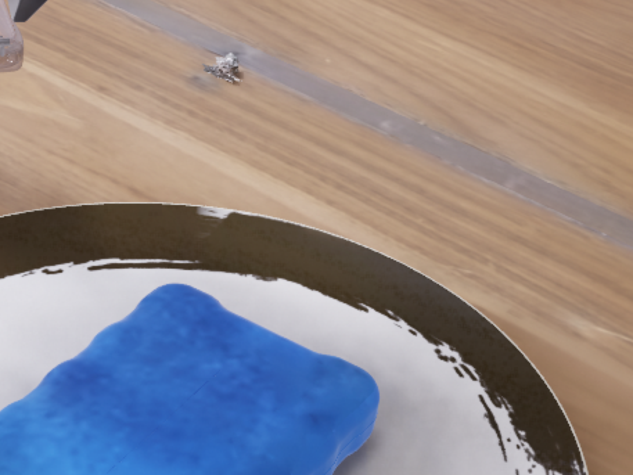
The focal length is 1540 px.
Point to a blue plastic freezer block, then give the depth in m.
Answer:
[195,385], 0.472 m

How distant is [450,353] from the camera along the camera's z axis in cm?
53.2

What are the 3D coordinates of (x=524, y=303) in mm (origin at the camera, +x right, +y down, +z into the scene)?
(78, 25, 581)

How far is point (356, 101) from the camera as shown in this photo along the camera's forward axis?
690 mm

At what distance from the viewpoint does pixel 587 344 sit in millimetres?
566

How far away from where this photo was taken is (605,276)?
1.979 feet

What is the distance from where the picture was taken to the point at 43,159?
61.8cm

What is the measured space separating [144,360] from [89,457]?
46mm

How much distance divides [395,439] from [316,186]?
15.5 centimetres

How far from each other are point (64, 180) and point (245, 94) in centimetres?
10.8

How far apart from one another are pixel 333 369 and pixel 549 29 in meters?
0.34

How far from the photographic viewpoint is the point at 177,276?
1.823 ft

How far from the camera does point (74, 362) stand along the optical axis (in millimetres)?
473

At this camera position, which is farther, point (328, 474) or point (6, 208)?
point (6, 208)

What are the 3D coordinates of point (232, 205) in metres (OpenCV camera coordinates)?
(-0.033, -0.013, 0.609)

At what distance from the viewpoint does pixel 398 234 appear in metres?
0.61

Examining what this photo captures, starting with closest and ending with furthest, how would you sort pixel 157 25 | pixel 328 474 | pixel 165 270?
1. pixel 328 474
2. pixel 165 270
3. pixel 157 25
